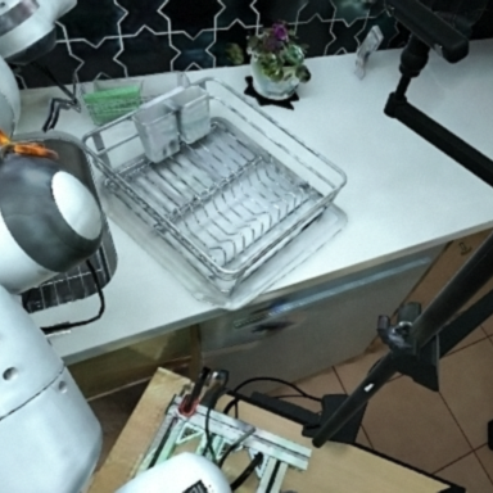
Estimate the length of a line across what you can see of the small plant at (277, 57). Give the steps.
Physical size ~ 17.8 cm
Edge pixels: (276, 20), (280, 99)
Size in pixels = sqrt((280 - 276)**2 + (99 - 20)**2) = 79 px
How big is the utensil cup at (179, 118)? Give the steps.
Physical size ~ 15.7 cm
Edge pixels: (140, 138), (209, 104)
Size in pixels = sqrt((209 - 140)**2 + (138 - 104)**2) = 77 px
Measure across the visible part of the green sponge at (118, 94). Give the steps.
Physical size ~ 10.8 cm
Edge pixels: (84, 100), (139, 91)
Size in pixels = sqrt((139 - 84)**2 + (100 - 91)**2) = 56 px
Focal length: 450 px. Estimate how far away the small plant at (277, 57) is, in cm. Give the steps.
Distance from the camera = focal length * physical size / size in pixels = 450 * 17.8 / 79 = 101.4 cm
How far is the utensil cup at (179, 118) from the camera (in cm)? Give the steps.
Distance from the camera = focal length * physical size / size in pixels = 450 * 15.7 / 77 = 91.8 cm
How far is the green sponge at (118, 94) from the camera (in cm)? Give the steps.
Distance from the camera = focal length * physical size / size in pixels = 450 * 10.8 / 56 = 86.8 cm
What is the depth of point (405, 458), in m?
1.583
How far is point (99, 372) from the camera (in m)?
0.837
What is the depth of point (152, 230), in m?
0.850
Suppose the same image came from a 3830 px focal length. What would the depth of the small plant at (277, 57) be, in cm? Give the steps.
Distance from the camera = focal length * physical size / size in pixels = 3830 * 17.8 / 79 = 863.0 cm
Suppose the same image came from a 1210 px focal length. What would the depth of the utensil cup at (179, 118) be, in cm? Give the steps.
Distance from the camera = focal length * physical size / size in pixels = 1210 * 15.7 / 77 = 246.7 cm
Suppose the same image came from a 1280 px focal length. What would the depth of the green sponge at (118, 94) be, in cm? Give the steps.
Distance from the camera = focal length * physical size / size in pixels = 1280 * 10.8 / 56 = 246.9 cm
